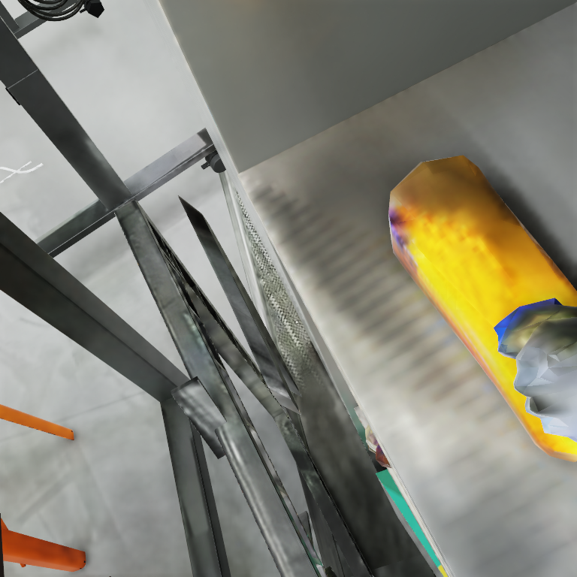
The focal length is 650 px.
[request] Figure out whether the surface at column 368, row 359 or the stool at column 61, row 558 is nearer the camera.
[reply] The surface at column 368, row 359
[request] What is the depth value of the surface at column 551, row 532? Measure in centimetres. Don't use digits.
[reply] Twenty centimetres
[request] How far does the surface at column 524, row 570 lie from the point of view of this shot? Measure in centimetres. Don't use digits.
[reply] Twenty centimetres
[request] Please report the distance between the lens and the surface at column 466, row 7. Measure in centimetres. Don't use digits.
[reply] Twenty-seven centimetres
